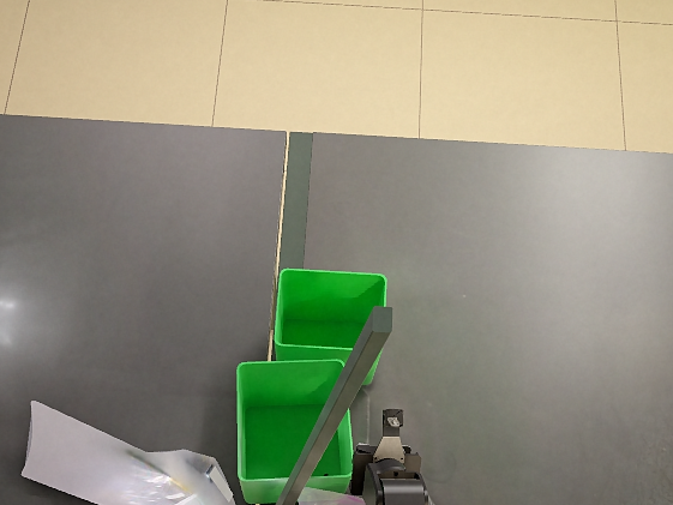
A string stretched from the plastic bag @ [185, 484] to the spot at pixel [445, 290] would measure 63 cm.
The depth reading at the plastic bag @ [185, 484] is 195 cm.
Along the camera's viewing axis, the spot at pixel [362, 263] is 224 cm out.
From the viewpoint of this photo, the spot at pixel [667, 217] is 231 cm away.
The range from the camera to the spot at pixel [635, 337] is 219 cm.
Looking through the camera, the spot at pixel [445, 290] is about 222 cm away.
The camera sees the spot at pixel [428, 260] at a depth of 225 cm.
